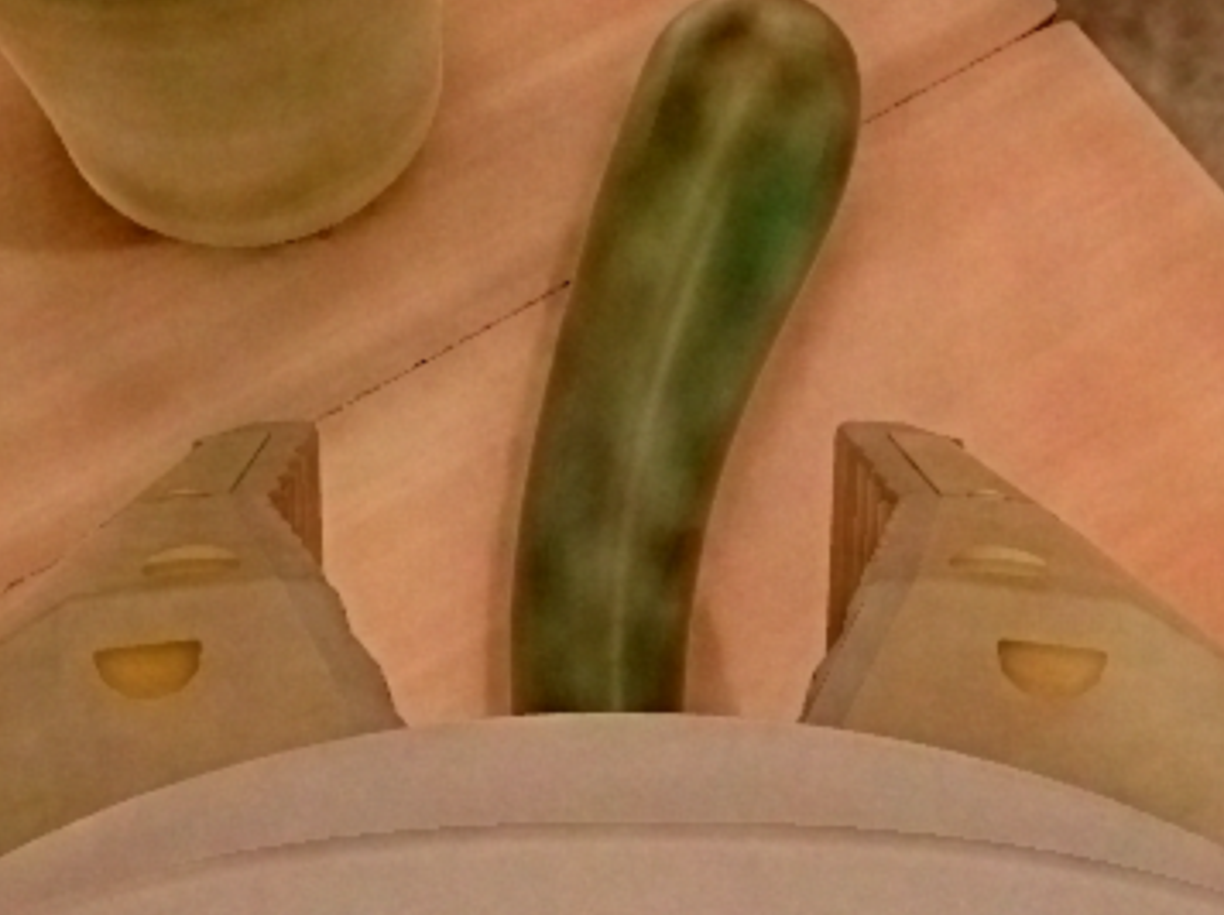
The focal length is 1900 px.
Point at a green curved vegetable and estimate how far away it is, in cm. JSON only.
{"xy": [738, 231], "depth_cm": 25.3}
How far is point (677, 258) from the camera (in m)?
0.251
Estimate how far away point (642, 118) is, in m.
0.264
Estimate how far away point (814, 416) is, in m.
0.275
